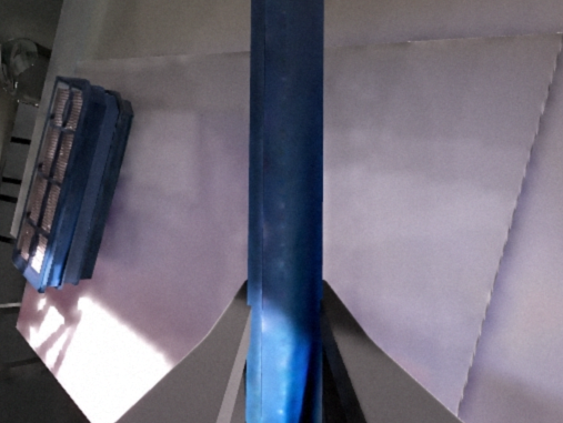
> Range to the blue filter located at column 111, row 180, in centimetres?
36.3 centimetres
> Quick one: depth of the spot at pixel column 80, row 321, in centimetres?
38.0 centimetres
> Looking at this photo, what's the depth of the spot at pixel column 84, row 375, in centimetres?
36.3 centimetres
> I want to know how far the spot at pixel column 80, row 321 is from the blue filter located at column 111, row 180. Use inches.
6.3 inches
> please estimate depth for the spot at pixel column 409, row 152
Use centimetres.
20.0 centimetres
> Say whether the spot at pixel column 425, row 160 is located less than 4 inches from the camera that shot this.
no
